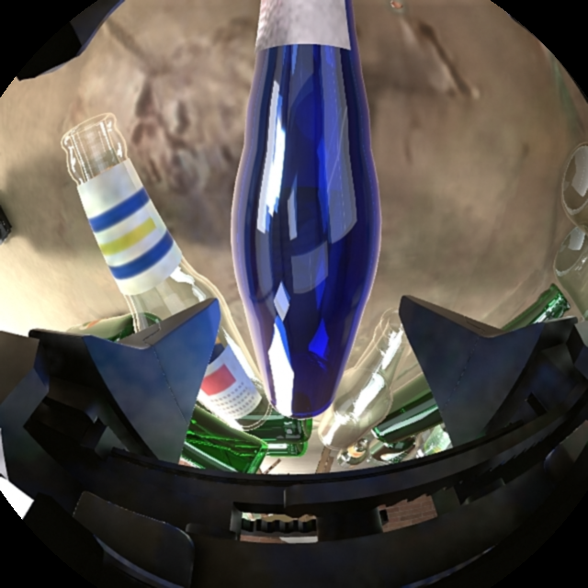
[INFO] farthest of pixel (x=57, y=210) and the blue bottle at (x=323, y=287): pixel (x=57, y=210)
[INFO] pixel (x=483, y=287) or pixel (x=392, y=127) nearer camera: pixel (x=392, y=127)
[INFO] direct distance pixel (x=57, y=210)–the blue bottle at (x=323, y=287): 8.1 inches
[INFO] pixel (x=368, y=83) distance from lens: 2.9 inches
